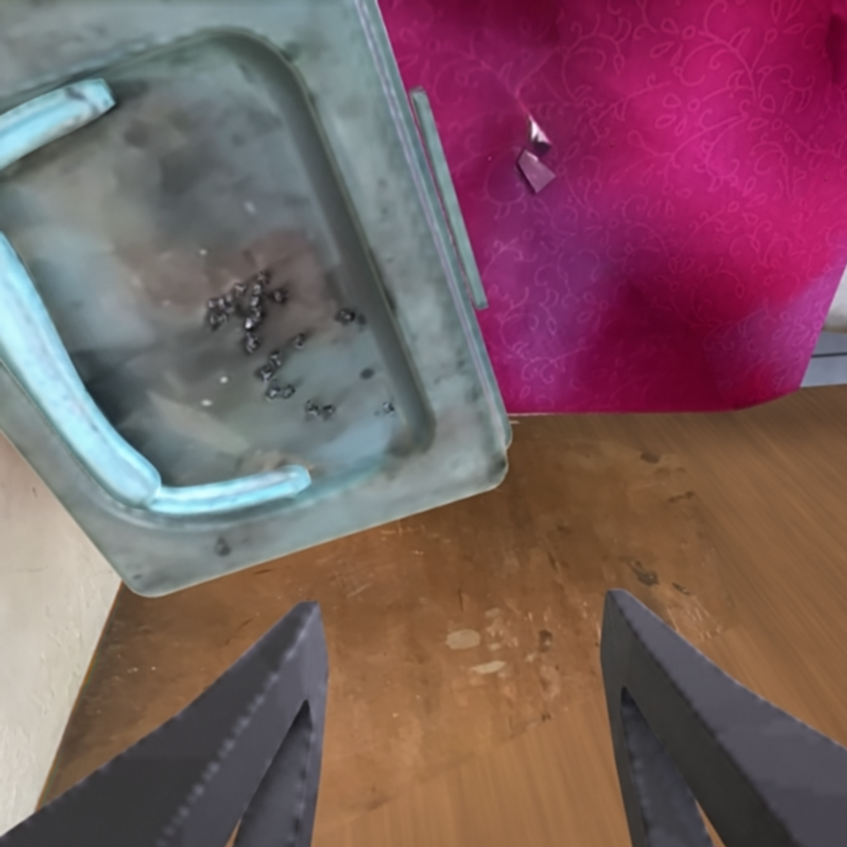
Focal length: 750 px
Looking at this photo, what's the depth of point column 372, row 52, in cm? No need to be exact. Digits only.

14

Can you tell how far point column 663, row 273 is from the camera, in cm? No need to be exact. Digits only.

29

what's the side-to-side gap from the fingers to point column 663, row 273
Give it in cm. No need to be exact. Digits only. Positive means left.

-8

